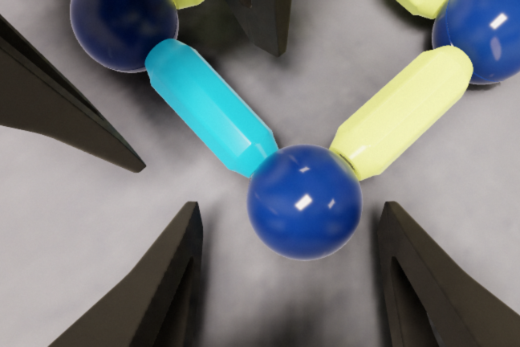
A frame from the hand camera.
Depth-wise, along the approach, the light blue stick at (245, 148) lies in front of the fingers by 0.7 inches.
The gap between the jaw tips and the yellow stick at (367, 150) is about 1.1 inches.
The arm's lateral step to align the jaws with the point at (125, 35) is 2.0 inches left.
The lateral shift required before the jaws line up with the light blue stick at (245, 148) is 0.5 inches left.
